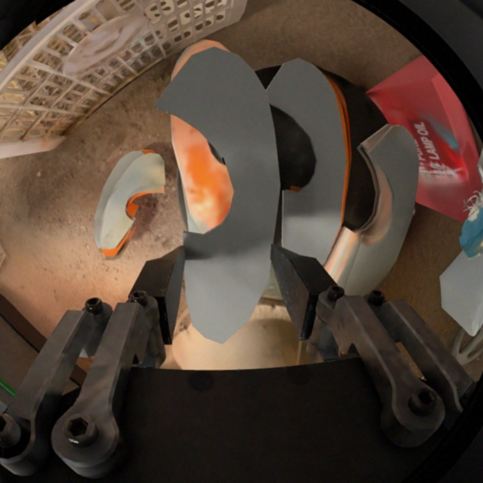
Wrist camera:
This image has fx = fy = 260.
Is the separation between the white plastic crate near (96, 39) and the tool tip below 10 centimeters?
A: Yes B: No
=> B
